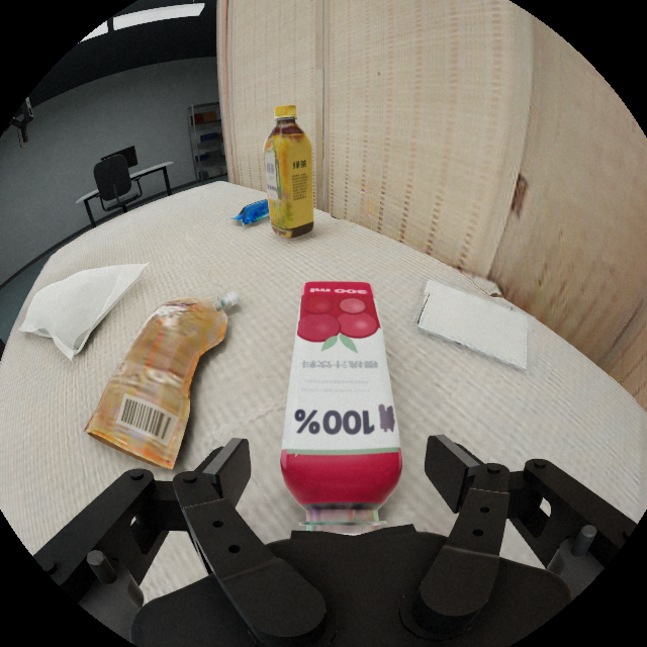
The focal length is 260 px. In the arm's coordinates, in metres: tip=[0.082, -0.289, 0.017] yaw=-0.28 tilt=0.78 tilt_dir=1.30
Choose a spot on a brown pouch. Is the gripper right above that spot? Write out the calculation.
Brown pouch: pixel (154, 427)
Where the gripper would land: (335, 473)
Gap right in the picture: about -0.126 m
Gap up in the picture: about 0.014 m
Picture right, in the arm's axes = (cos(yaw), sin(yaw)) = (cos(-0.28), sin(-0.28)) = (0.961, -0.276)
Picture up, in the arm's axes = (-sin(yaw), cos(yaw)) = (0.276, 0.961)
Move = gap right * picture right + gap up * picture up = -0.126 * (0.961, -0.276) + 0.014 * (0.276, 0.961) = (-0.117, 0.048) m
Goal = tip + move = (0.082, -0.289) + (-0.117, 0.048) = (-0.035, -0.241) m
Distance to move = sqrt((-0.117)^2 + 0.048^2) = 0.126 m
Lined up (within 0.02 m)? 0.126 >= 0.02, so no
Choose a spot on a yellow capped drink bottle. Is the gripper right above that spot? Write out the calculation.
Yellow capped drink bottle: pixel (293, 182)
Where the gripper would land: (335, 473)
Gap right in the picture: about -0.050 m
Gap up in the picture: about 0.329 m
Picture right, in the arm's axes = (cos(yaw), sin(yaw)) = (cos(-0.28), sin(-0.28)) = (0.961, -0.276)
Picture up, in the arm's axes = (-sin(yaw), cos(yaw)) = (0.276, 0.961)
Move = gap right * picture right + gap up * picture up = -0.050 * (0.961, -0.276) + 0.329 * (0.276, 0.961) = (0.043, 0.330) m
Goal = tip + move = (0.082, -0.289) + (0.043, 0.330) = (0.125, 0.041) m
Distance to move = sqrt(0.043^2 + 0.330^2) = 0.333 m
Lined up (within 0.02 m)? 0.333 >= 0.02, so no
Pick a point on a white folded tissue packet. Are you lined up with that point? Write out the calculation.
White folded tissue packet: pixel (477, 324)
Where the gripper would land: (335, 473)
Gap right in the picture: about 0.152 m
Gap up in the picture: about 0.132 m
Picture right, in the arm's axes = (cos(yaw), sin(yaw)) = (cos(-0.28), sin(-0.28)) = (0.961, -0.276)
Picture up, in the arm's axes = (-sin(yaw), cos(yaw)) = (0.276, 0.961)
Move = gap right * picture right + gap up * picture up = 0.152 * (0.961, -0.276) + 0.132 * (0.276, 0.961) = (0.183, 0.085) m
Goal = tip + move = (0.082, -0.289) + (0.183, 0.085) = (0.265, -0.204) m
Distance to move = sqrt(0.183^2 + 0.085^2) = 0.202 m
Lined up (within 0.02 m)? 0.202 >= 0.02, so no
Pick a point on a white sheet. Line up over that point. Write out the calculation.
White sheet: pixel (65, 314)
Where the gripper would land: (335, 473)
Gap right in the picture: about -0.336 m
Gap up in the picture: about 0.119 m
Picture right, in the arm's axes = (cos(yaw), sin(yaw)) = (cos(-0.28), sin(-0.28)) = (0.961, -0.276)
Picture up, in the arm's axes = (-sin(yaw), cos(yaw)) = (0.276, 0.961)
Move = gap right * picture right + gap up * picture up = -0.336 * (0.961, -0.276) + 0.119 * (0.276, 0.961) = (-0.290, 0.207) m
Goal = tip + move = (0.082, -0.289) + (-0.290, 0.207) = (-0.208, -0.082) m
Distance to move = sqrt((-0.290)^2 + 0.207^2) = 0.356 m
Lined up to begin with (within 0.02 m)? 0.356 >= 0.02, so no
